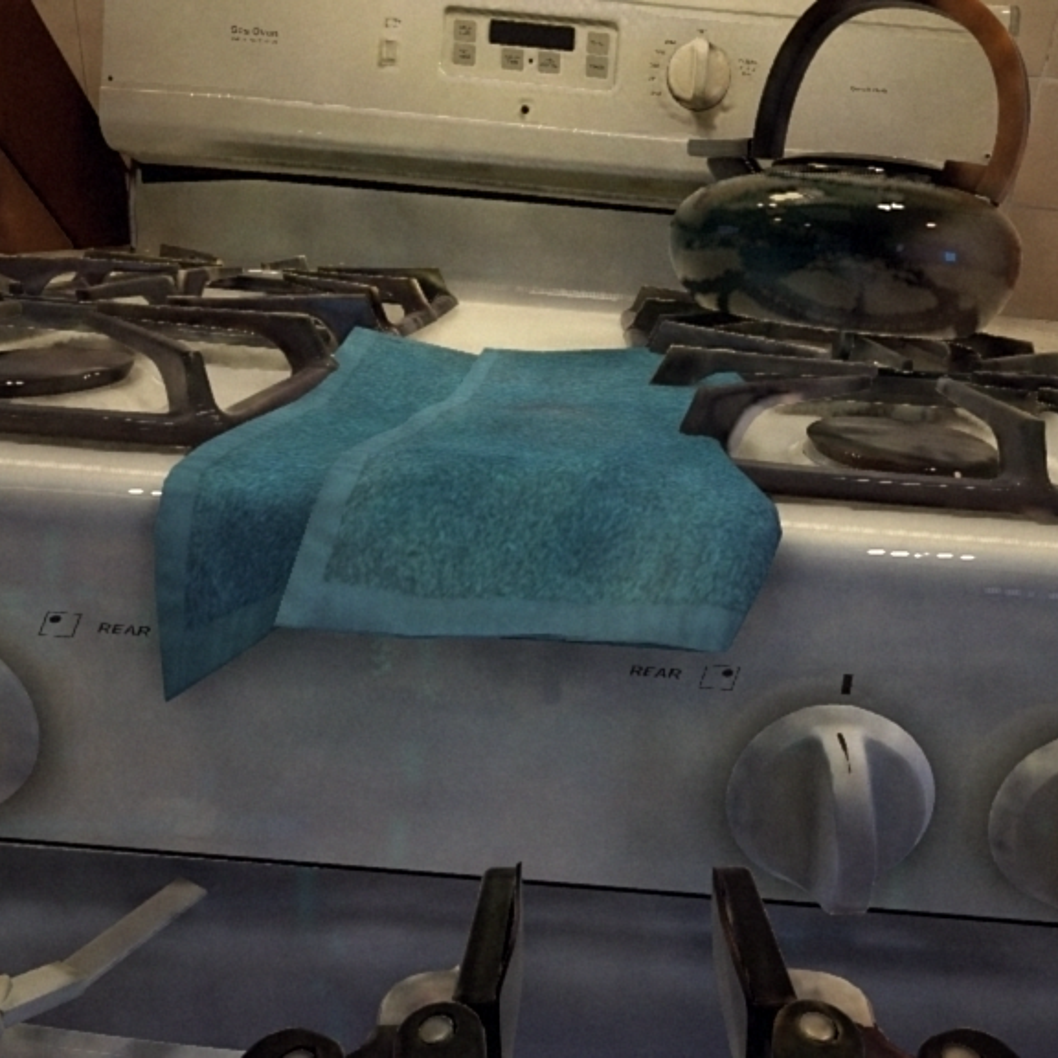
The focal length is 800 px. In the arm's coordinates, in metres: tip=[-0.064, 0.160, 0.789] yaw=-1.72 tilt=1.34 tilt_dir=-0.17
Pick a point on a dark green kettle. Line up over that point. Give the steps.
Dark green kettle: at (945, 239)
Going straight down, the gripper lands: below the picture
Error right in the picture ≈ 0.173 m
Error up in the picture ≈ 0.342 m
Picture right, in the arm's axes = (cos(yaw), sin(yaw)) = (cos(-1.72), sin(-1.72)) = (-0.149, -0.989)
Picture up, in the arm's axes = (-sin(yaw), cos(yaw)) = (0.989, -0.149)
Move = error right · picture right + error up · picture up = 0.173 · (-0.149, -0.989) + 0.342 · (0.989, -0.149) = (0.312, -0.222) m
Target = tip + move = (-0.064, 0.160) + (0.312, -0.222) = (0.248, -0.062) m
Length of the move = √(0.312² + (-0.222)²) = 0.383 m
Lined up already (within 0.02 m)? 0.383 ≥ 0.02, so no
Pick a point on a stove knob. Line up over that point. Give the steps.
Stove knob: at (845, 781)
Going straight down, the gripper lands: below the picture
Error right in the picture ≈ 0.060 m
Error up in the picture ≈ 0.046 m
Picture right, in the arm's axes = (cos(yaw), sin(yaw)) = (cos(-1.72), sin(-1.72)) = (-0.149, -0.989)
Picture up, in the arm's axes = (-sin(yaw), cos(yaw)) = (0.989, -0.149)
Move = error right · picture right + error up · picture up = 0.060 · (-0.149, -0.989) + 0.046 · (0.989, -0.149) = (0.037, -0.066) m
Target = tip + move = (-0.064, 0.160) + (0.037, -0.066) = (-0.027, 0.094) m
Length of the move = √(0.037² + (-0.066)²) = 0.076 m
Lined up already (within 0.02 m)? 0.076 ≥ 0.02, so no
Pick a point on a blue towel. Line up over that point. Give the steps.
Blue towel: at (302, 533)
Going straight down, the gripper lands: below the picture
Error right in the picture ≈ -0.086 m
Error up in the picture ≈ 0.074 m
Picture right, in the arm's axes = (cos(yaw), sin(yaw)) = (cos(-1.72), sin(-1.72)) = (-0.149, -0.989)
Picture up, in the arm's axes = (-sin(yaw), cos(yaw)) = (0.989, -0.149)
Move = error right · picture right + error up · picture up = -0.086 · (-0.149, -0.989) + 0.074 · (0.989, -0.149) = (0.086, 0.074) m
Target = tip + move = (-0.064, 0.160) + (0.086, 0.074) = (0.022, 0.234) m
Length of the move = √(0.086² + 0.074²) = 0.113 m
Lined up already (within 0.02 m)? 0.113 ≥ 0.02, so no
